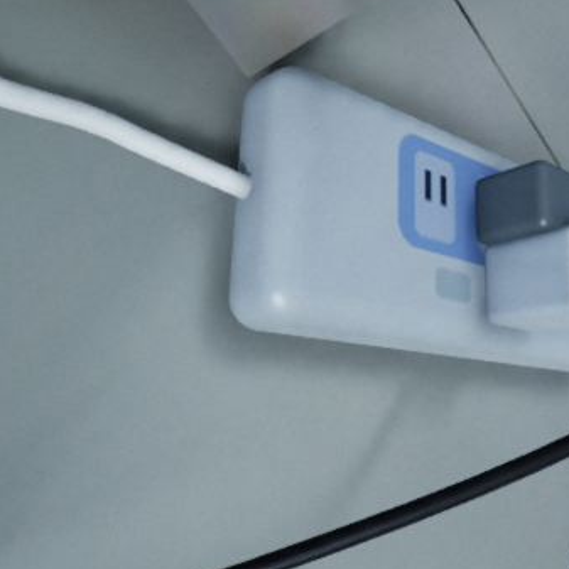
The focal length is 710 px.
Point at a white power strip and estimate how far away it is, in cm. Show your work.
Position in the image: (409, 227)
Edges: (416, 351), (445, 131)
Apparent size = √((445 − 416)² + (351 − 131)²) = 222 px
Real size ≈ 8.0 cm
Distance from the camera = focal length × real size ÷ apparent size = 710 × 8.0 ÷ 222 = 25.6 cm
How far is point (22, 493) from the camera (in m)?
0.169
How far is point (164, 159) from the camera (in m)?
0.201
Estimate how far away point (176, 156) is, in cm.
20.1
